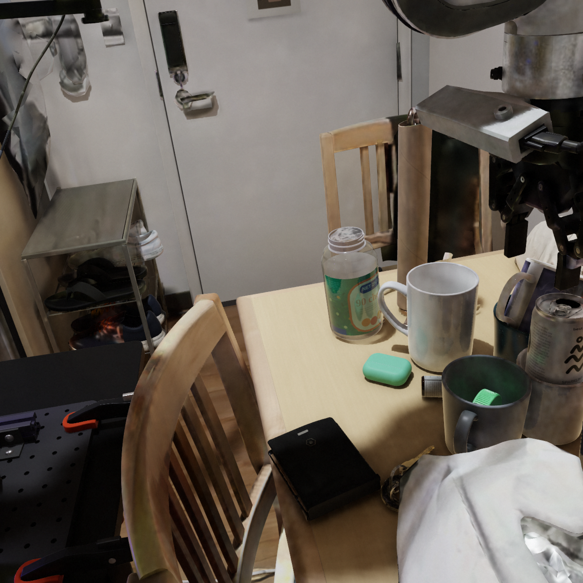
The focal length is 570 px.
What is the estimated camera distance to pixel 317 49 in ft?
6.926

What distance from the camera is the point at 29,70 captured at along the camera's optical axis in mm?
1778

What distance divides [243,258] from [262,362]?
1661 mm

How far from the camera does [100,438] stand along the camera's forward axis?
2.272 ft

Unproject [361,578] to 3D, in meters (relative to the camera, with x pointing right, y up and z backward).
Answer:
(0.063, -0.255, -0.509)

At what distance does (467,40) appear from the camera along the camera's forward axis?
1.894 m

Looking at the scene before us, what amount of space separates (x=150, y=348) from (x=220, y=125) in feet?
2.942

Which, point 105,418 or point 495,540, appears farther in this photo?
point 105,418

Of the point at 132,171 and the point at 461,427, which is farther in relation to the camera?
the point at 132,171

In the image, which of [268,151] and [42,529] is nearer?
[42,529]

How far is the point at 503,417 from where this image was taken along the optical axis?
1.849 ft

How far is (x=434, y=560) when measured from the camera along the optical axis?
17.08 inches

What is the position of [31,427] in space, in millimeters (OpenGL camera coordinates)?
(-308, -161, -678)

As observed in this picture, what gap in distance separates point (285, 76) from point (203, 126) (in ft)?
1.178

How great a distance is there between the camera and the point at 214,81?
2.098 meters

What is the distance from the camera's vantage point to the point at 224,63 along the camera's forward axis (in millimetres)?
2077

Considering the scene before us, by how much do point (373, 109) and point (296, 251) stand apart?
0.658m
